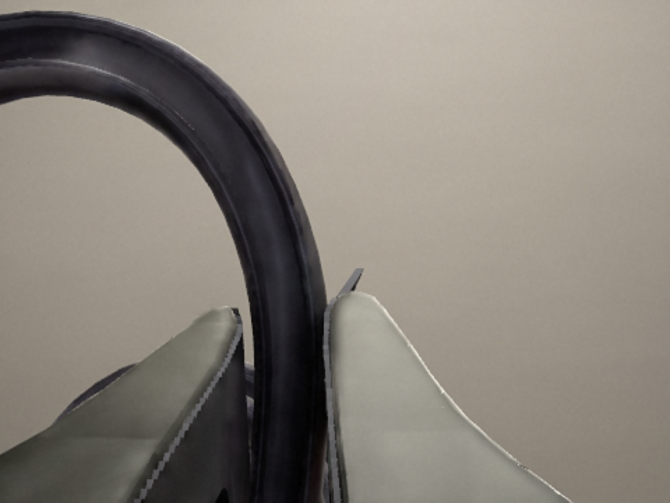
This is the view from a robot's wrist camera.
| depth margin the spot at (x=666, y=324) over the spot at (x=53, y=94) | 1.33 m |
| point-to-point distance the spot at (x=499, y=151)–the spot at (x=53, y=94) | 1.47 m |
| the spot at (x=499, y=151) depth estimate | 1.52 m |
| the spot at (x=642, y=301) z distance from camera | 1.43 m |
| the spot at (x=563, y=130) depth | 1.54 m |
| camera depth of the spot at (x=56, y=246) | 1.46 m |
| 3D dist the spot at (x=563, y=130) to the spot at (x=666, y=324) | 0.36 m |
